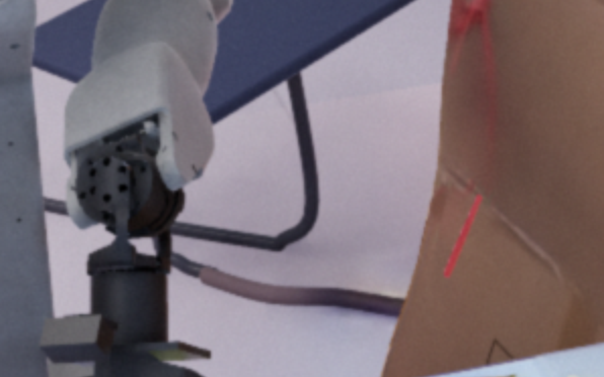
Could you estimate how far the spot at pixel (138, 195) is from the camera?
1.31 m

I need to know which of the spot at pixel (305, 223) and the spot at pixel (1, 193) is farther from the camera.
the spot at pixel (305, 223)

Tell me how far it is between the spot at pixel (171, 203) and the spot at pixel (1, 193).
0.25 m

